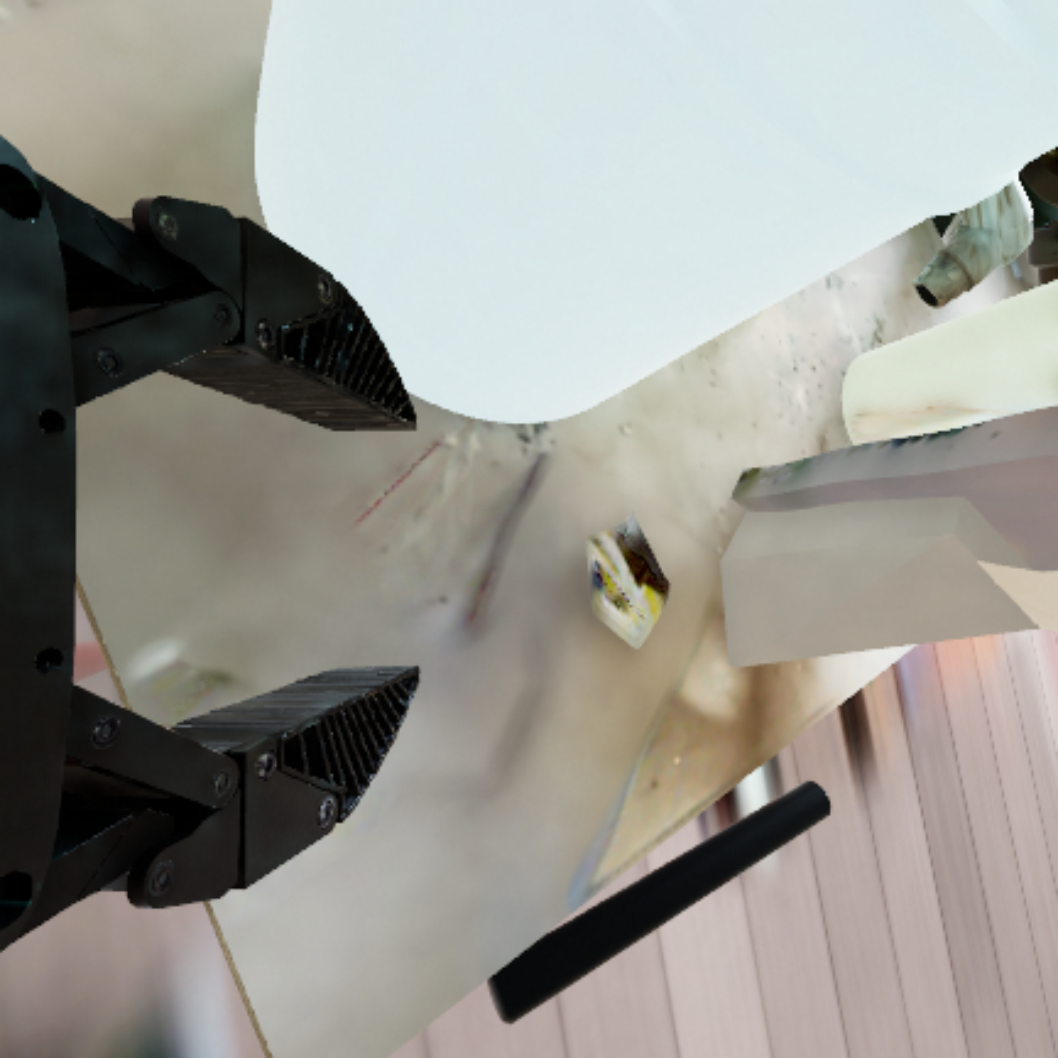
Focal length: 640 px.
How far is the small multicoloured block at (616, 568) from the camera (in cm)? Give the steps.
Physical span ~ 5.0 cm
Opposite edges: (598, 531), (648, 631)
Span in pixels = sqrt((648 - 598)**2 + (631 - 531)**2) = 112 px
Depth = focal length * physical span / span in pixels = 640 * 5.0 / 112 = 28.6 cm
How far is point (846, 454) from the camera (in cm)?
26.8
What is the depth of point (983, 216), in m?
0.27
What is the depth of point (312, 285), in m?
0.13
